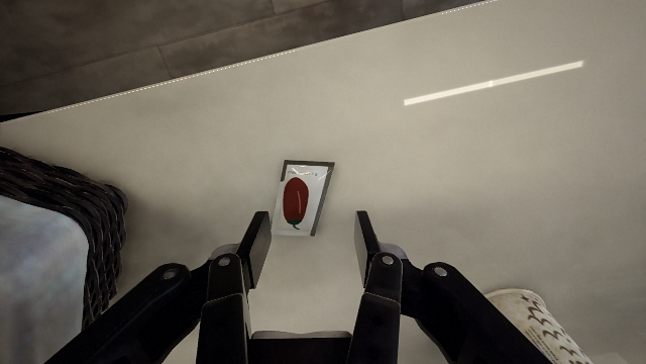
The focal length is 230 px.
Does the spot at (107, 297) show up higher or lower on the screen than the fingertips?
lower
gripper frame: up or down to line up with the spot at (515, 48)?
up
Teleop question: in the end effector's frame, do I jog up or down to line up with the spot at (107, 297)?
down
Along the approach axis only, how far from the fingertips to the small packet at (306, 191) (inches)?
1.1
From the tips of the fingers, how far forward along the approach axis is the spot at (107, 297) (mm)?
14
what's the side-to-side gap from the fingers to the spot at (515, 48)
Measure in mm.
123 right
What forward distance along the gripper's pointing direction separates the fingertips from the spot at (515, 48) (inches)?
1.6
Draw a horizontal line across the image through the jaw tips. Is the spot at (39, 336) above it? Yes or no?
no
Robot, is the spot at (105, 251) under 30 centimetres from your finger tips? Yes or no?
yes
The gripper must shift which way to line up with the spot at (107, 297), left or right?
left
